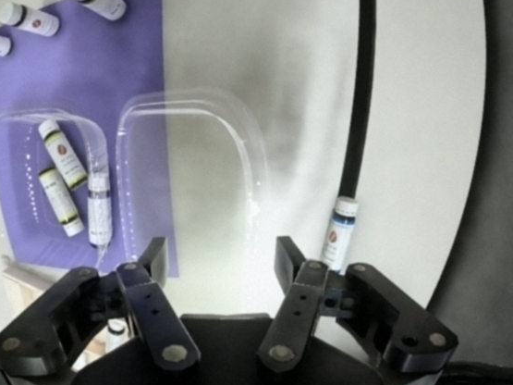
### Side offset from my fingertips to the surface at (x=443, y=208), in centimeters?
My estimate is 24.9 cm right.

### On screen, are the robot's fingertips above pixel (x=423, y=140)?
No.

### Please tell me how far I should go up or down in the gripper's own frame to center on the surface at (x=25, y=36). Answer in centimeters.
Move 19.5 cm up.

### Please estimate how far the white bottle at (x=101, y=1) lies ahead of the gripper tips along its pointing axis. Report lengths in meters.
0.072 m.

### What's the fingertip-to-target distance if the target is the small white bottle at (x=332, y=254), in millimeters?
My estimate: 153 mm.

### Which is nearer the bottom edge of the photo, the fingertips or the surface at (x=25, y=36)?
The fingertips are nearer the bottom of the photo than the surface at (x=25, y=36).

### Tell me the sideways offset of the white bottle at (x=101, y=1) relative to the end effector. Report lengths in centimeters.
From here, 10.1 cm left.

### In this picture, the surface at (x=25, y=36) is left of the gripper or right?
Left.

